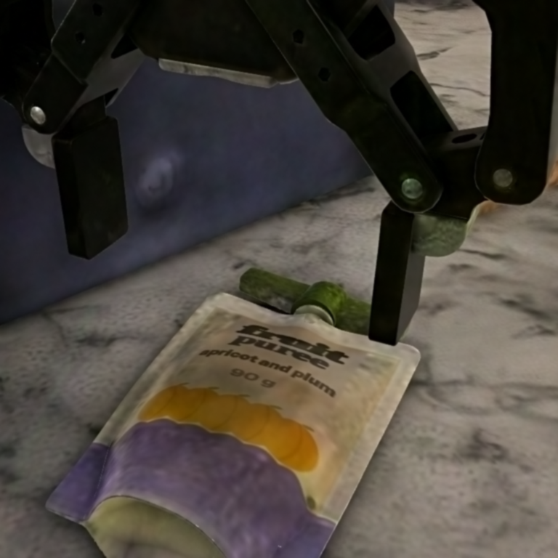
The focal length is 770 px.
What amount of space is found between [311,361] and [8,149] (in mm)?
124

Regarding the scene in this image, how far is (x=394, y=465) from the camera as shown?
9.08 inches

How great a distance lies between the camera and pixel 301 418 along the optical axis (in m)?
0.213

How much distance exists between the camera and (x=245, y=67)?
6.68 inches

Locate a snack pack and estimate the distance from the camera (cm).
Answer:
(216, 405), 21.1 cm

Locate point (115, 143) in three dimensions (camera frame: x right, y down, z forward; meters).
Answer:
(-0.047, -0.039, 0.221)

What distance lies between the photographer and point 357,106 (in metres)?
0.156

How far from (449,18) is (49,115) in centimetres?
53.3

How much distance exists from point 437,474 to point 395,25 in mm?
128

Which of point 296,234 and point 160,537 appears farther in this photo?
point 296,234

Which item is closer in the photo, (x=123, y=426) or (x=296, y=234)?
(x=123, y=426)

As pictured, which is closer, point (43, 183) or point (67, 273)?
point (43, 183)

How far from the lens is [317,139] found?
0.357 meters

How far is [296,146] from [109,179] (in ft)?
0.471

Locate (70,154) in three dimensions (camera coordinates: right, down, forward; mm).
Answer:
(-55, -33, 204)

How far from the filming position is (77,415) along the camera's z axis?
0.815 ft

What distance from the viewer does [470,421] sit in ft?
0.807

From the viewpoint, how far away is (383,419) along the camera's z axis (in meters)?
0.231
